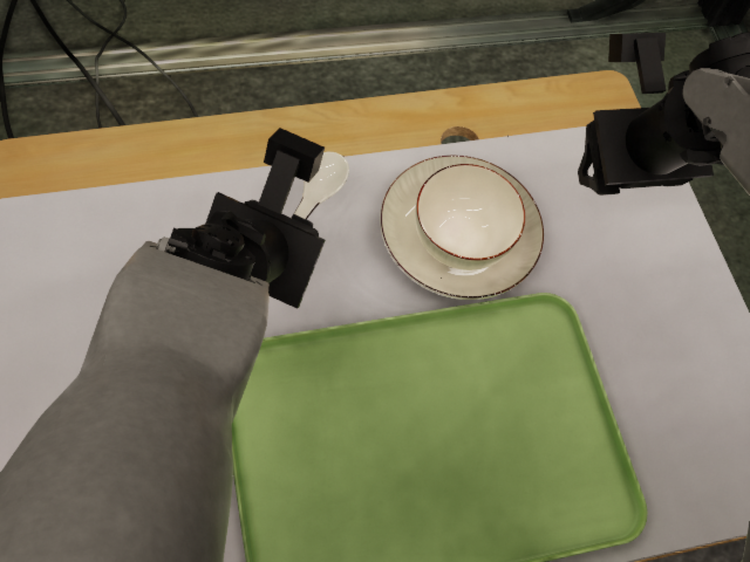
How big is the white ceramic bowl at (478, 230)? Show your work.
Real span ≈ 11.8 cm
Edge pixels: (414, 217), (524, 217)
Span in pixels = 524 − 414 = 110 px
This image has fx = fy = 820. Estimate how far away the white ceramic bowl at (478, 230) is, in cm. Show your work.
Depth = focal length × real span / span in pixels = 820 × 11.8 / 110 = 88.0 cm
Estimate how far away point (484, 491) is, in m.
0.782
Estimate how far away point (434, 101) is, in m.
1.030
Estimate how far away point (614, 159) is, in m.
0.701
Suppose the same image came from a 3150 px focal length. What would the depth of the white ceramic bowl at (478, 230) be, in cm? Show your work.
Depth = focal length × real span / span in pixels = 3150 × 11.8 / 110 = 337.9 cm
